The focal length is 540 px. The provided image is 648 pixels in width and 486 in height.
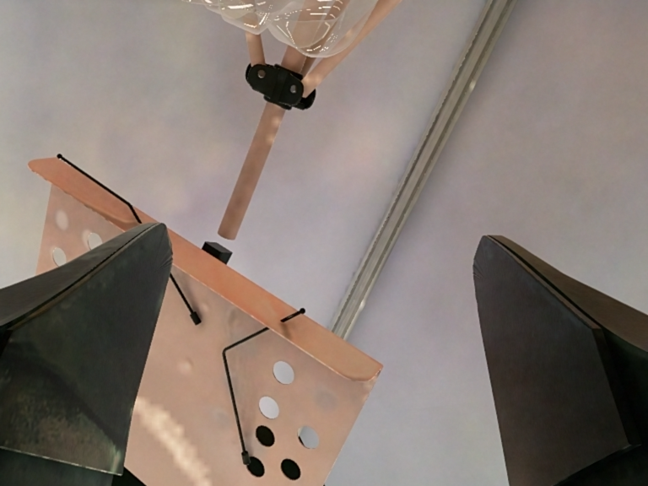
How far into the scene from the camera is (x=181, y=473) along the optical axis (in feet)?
1.84

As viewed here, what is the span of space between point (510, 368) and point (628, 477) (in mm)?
42

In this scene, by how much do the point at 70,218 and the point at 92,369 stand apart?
1.668 feet

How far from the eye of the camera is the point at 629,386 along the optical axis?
0.08 m

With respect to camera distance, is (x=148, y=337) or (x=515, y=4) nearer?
(x=148, y=337)

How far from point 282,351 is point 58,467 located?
376 mm

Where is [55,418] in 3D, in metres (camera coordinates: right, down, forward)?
(-0.047, 0.031, 0.093)

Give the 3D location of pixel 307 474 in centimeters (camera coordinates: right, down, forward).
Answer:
(-1.5, 20.9, 48.5)

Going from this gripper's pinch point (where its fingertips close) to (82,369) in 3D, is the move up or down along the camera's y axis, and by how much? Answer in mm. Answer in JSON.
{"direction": "down", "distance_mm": 30}

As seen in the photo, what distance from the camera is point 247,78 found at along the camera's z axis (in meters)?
0.46

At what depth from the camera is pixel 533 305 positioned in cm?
10.9

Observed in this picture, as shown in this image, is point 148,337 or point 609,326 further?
point 148,337

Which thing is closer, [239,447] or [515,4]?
[239,447]

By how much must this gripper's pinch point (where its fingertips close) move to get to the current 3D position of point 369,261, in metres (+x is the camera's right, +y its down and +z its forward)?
(0.080, 0.037, 0.790)

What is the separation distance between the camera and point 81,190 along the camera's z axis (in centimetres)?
51.0

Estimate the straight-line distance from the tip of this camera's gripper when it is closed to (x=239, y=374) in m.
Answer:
0.39

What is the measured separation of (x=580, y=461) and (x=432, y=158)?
0.82m

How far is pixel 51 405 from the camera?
0.09m

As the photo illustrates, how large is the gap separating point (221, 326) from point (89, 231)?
0.590 feet

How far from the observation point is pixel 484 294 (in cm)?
14.1

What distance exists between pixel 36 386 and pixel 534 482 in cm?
9.5

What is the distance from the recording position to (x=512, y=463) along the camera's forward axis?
120 mm

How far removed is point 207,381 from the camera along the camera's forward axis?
1.702ft

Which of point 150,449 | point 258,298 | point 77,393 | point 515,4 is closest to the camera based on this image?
point 77,393

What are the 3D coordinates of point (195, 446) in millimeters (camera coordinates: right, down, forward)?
(-131, 207, 544)

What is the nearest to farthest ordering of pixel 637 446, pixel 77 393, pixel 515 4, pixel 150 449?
pixel 637 446
pixel 77 393
pixel 150 449
pixel 515 4

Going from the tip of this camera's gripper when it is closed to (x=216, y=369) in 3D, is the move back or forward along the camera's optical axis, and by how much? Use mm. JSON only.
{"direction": "forward", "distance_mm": 367}
